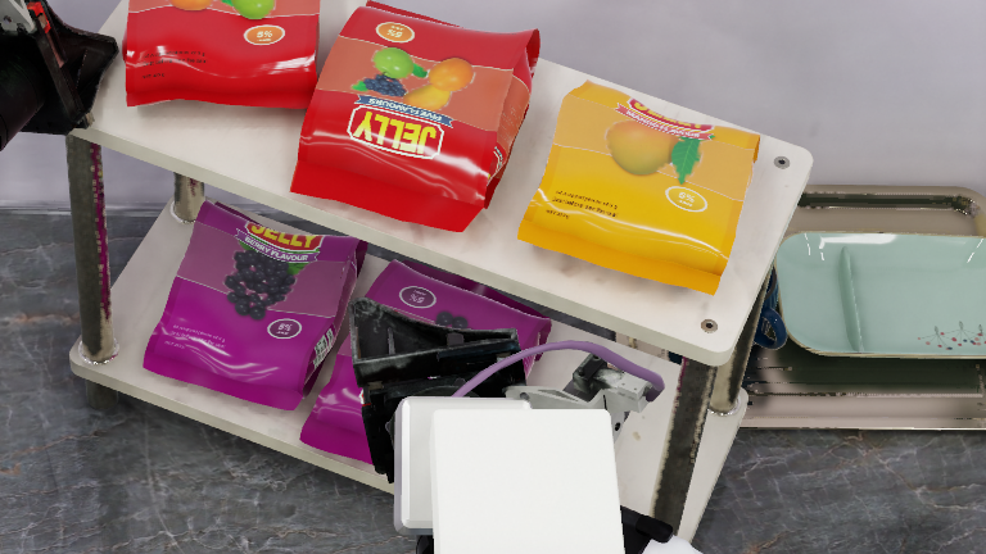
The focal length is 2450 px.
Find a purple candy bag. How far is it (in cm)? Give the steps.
Pixel: (279, 298)
Opposite edges: (174, 277), (337, 334)
Span in the image = sqrt((337 - 174)^2 + (334 - 277)^2) = 173 px
Physical span: about 13.4 cm
Distance from the camera = focal length * physical span / span in the image = 2450 * 13.4 / 173 = 189.8 cm
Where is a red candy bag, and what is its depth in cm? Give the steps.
Pixel: (458, 121)
Opposite edges: (314, 91), (517, 135)
Span in the image = sqrt((517 - 314)^2 + (135 - 91)^2) = 208 px
Physical span: about 13.9 cm
Distance from the camera = focal length * physical span / span in the image = 2450 * 13.9 / 208 = 163.7 cm
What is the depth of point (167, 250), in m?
1.978
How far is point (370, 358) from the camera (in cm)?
146.1
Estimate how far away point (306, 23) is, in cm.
166.7
